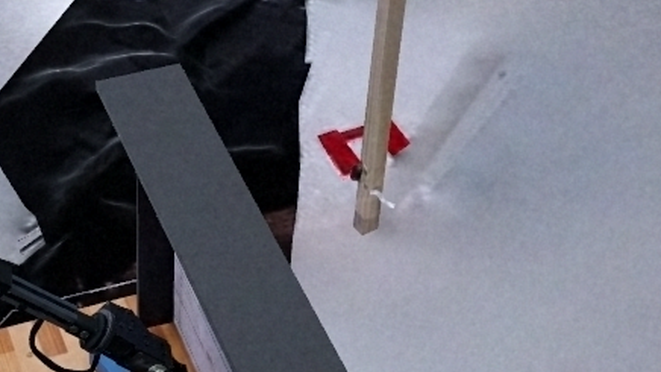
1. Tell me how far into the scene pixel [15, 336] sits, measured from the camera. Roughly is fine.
215 centimeters
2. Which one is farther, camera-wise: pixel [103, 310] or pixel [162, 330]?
pixel [162, 330]
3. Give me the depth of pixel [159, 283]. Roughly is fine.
212 centimeters
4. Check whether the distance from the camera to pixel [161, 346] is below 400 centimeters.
yes
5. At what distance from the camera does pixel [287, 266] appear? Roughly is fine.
170 centimeters
